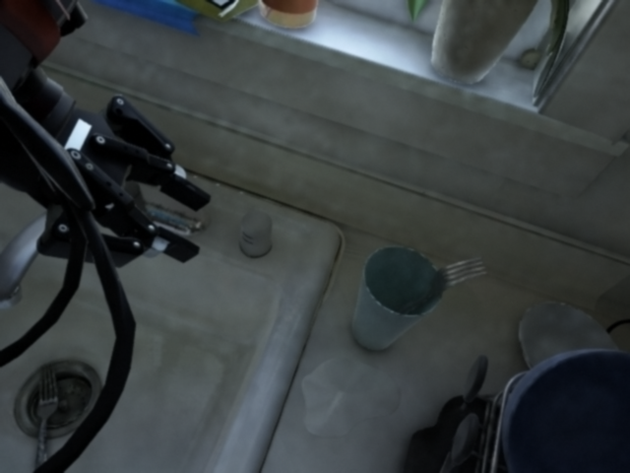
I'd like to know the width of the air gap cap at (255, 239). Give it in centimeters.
Approximately 4.0 cm
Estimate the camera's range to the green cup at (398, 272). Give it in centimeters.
Approximately 52.3 cm
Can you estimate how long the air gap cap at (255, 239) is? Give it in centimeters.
Approximately 6.8 cm
